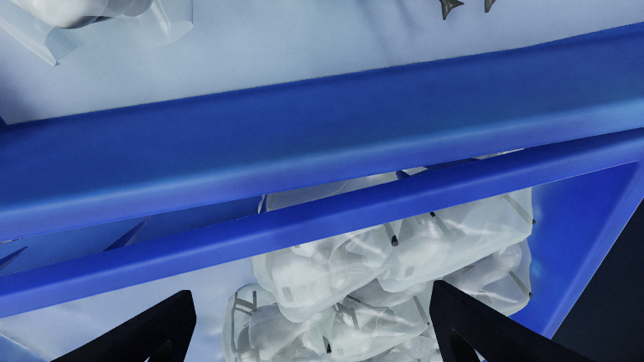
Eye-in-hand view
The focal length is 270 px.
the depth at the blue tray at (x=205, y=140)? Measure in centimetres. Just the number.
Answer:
13.7
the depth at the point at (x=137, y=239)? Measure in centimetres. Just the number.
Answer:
18.2
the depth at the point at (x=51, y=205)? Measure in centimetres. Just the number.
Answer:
11.3
